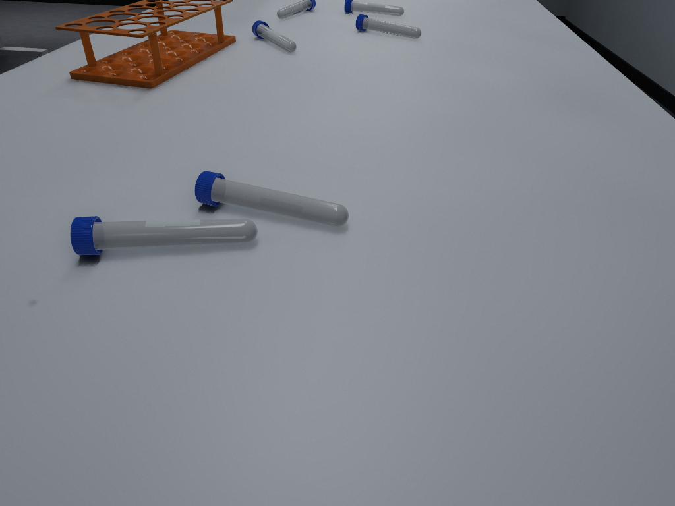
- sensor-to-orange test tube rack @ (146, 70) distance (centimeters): 54.5
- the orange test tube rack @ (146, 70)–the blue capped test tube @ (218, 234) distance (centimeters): 35.5
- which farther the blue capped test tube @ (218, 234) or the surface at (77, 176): surface at (77, 176)
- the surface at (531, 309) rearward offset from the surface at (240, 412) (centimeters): 5.3
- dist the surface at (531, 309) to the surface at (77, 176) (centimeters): 31.7
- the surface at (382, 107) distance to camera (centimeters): 48.6
